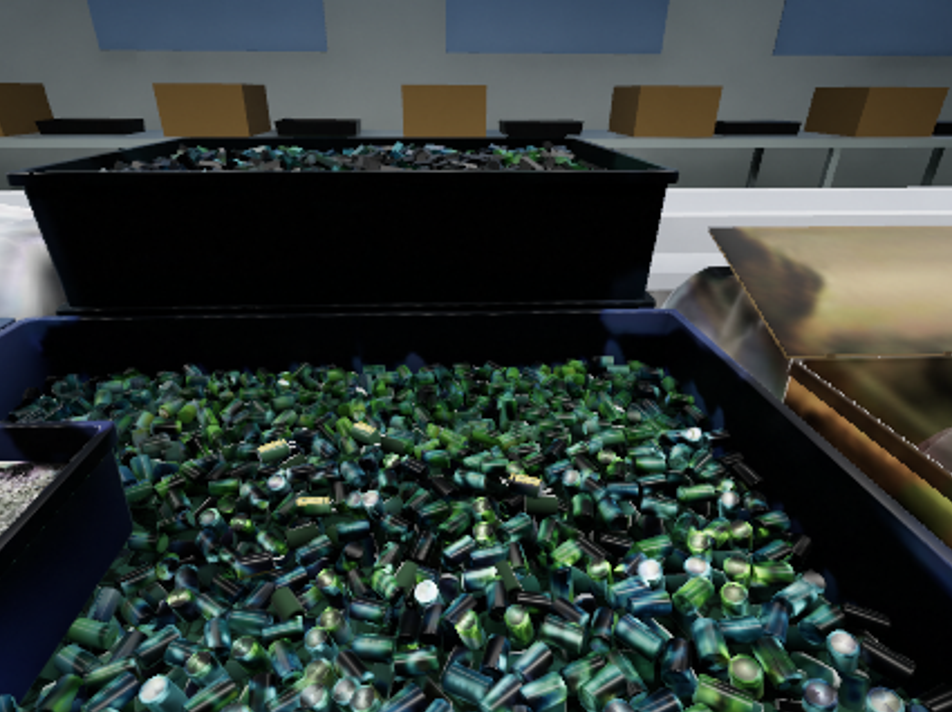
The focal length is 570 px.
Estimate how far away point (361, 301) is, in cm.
36.1
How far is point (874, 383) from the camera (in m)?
0.284
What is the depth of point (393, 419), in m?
0.303
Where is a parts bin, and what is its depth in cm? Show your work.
Position in the image: (133, 258)
Opposite edges: (38, 226), (658, 226)
Size in the image = 658 - 38 = 620 px
Real size ≈ 36.4 cm
Distance from the camera = focal length × real size / size in the image = 570 × 36.4 / 620 = 33.5 cm
